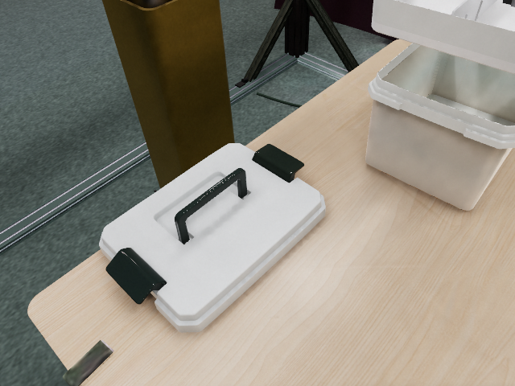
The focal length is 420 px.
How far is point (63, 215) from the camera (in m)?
1.393
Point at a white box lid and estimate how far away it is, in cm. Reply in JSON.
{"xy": [225, 242], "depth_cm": 47.8}
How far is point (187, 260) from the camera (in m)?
0.463
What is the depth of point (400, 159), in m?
0.541
